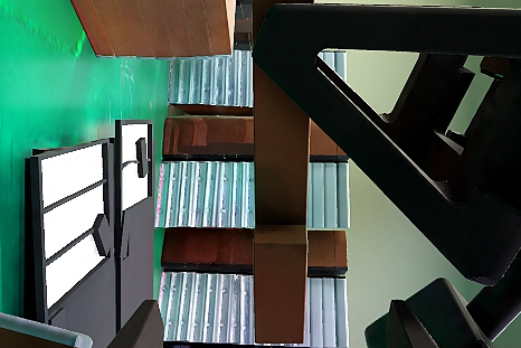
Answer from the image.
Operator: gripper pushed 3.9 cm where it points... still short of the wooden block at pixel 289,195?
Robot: no
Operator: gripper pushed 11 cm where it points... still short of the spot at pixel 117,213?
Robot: yes
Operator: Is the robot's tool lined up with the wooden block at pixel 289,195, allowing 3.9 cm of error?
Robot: yes
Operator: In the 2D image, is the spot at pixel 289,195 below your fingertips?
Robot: no
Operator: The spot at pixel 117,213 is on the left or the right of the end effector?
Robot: left
